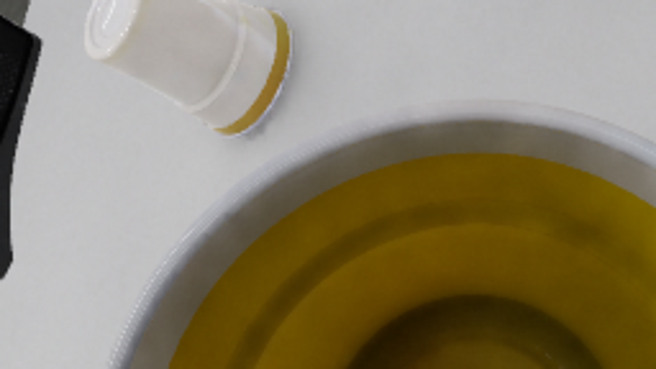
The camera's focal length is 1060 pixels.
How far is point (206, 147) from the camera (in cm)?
56.9
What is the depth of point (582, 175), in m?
0.110
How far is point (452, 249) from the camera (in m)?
0.141
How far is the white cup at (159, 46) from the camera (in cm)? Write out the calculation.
Physical size ≈ 9.7 cm
Edge pixels: (85, 25), (283, 82)
Size in the image = √((283 - 85)² + (82 - 25)²) = 206 px
Depth = focal length · physical size / size in the image = 1060 · 9.7 / 206 = 49.9 cm
